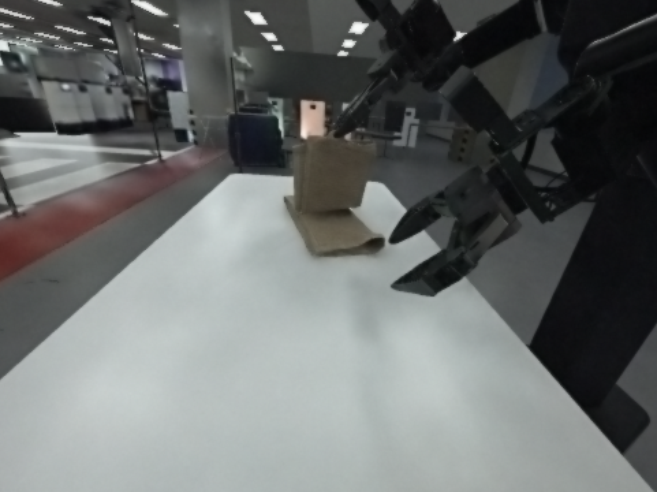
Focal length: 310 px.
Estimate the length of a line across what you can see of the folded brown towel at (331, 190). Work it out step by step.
Actual size ≈ 23.8 cm
Opposite edges: (326, 136), (338, 258)
Size in pixels = √((338 − 326)² + (258 − 136)²) = 123 px
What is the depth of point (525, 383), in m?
0.359
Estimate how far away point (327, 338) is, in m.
0.401
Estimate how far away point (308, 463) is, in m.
0.260
